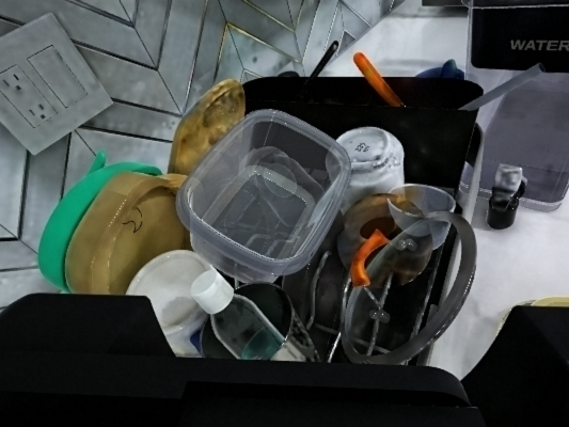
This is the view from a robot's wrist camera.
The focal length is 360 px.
[request] the depth at point (77, 116)?
[reply] 48.4 centimetres.
[request] Is the clear bottle near (248, 336) nearer than 48 centimetres to the camera or not? Reply YES or NO.
[reply] YES.
[request] Find the real distance, not the image one, between the glass pot lid near (410, 293) and the clear bottle near (248, 336).
[reply] 12.0 centimetres.
[request] Which of these is closer to the viewer: the clear container near (256, 169) or the glass pot lid near (410, 293)?
[reply] The glass pot lid.
